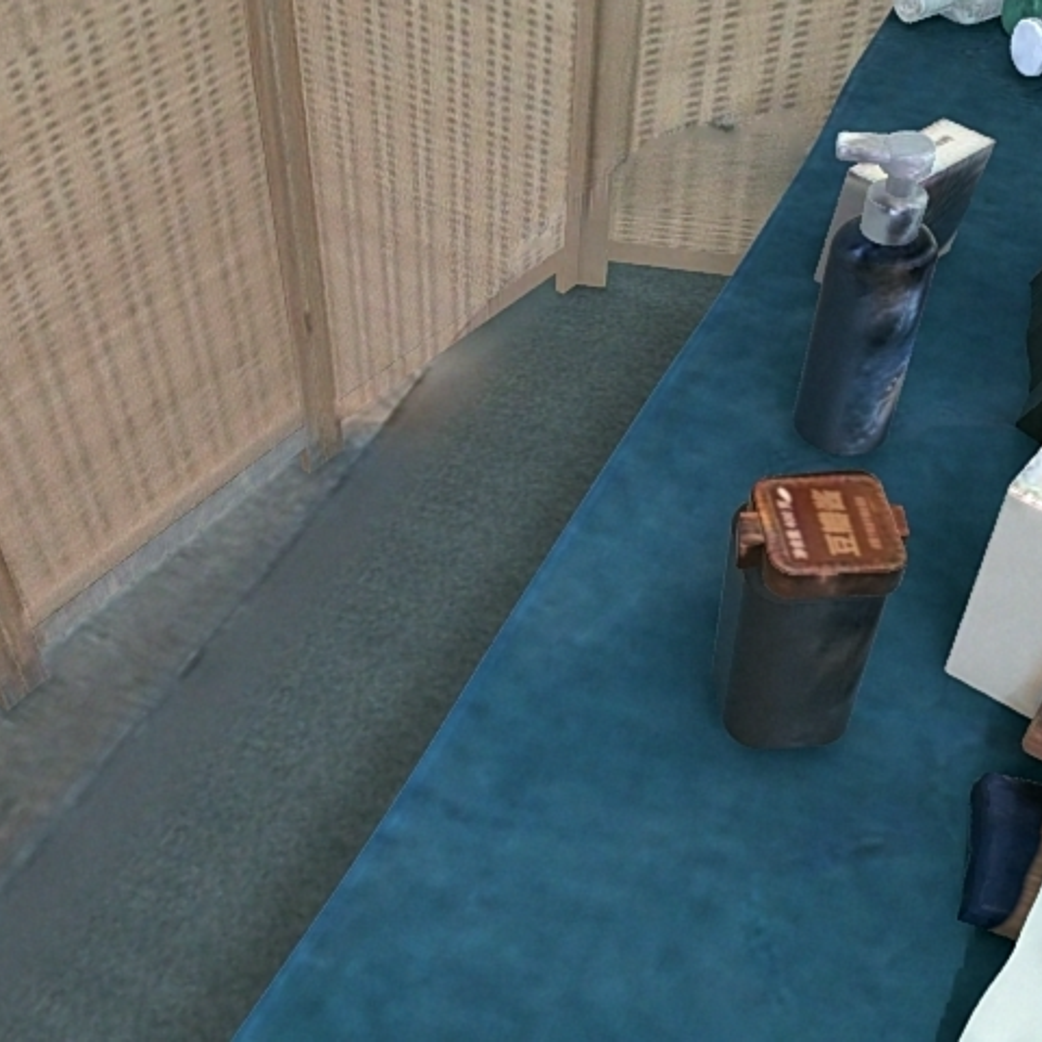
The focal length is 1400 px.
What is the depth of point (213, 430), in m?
1.616
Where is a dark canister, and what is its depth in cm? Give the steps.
Pixel: (826, 526)
Opposite edges: (735, 534), (909, 534)
Size in the image = 909 - 735 = 174 px
True size ≈ 6.7 cm
Depth = focal length * true size / size in the image = 1400 * 6.7 / 174 = 53.9 cm
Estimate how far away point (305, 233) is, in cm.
157.6
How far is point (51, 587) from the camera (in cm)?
152.2
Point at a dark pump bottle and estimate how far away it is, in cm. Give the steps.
Pixel: (891, 278)
Opposite edges: (814, 323), (911, 347)
Size in the image = sqrt((911 - 814)^2 + (347 - 323)^2) = 100 px
True size ≈ 4.9 cm
Depth = focal length * true size / size in the image = 1400 * 4.9 / 100 = 68.6 cm
